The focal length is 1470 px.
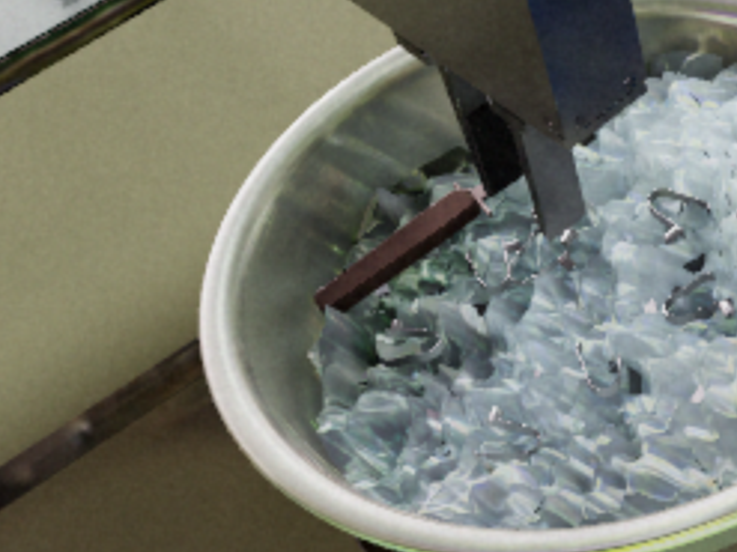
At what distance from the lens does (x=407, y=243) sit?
0.807 m

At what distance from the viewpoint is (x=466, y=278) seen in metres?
0.797

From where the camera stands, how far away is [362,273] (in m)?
0.808

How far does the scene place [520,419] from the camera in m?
0.732

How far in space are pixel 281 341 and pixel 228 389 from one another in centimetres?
8.0

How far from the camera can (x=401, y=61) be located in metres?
0.848

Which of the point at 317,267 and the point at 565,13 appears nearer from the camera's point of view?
the point at 565,13

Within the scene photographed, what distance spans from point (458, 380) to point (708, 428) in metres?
0.150

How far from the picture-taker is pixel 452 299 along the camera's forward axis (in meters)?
0.797

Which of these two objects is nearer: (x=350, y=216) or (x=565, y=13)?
(x=565, y=13)

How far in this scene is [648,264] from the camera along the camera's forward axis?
2.458 ft

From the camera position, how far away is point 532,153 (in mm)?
646

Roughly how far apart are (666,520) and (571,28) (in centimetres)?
20.1

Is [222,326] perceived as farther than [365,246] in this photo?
No

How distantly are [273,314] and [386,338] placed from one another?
63 mm

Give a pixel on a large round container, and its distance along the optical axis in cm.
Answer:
[249, 386], 71.3 cm

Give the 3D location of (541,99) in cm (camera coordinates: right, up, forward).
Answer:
(6.7, 6.8, 56.6)

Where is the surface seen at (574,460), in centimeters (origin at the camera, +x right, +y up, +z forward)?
(9.6, -8.7, 68.1)
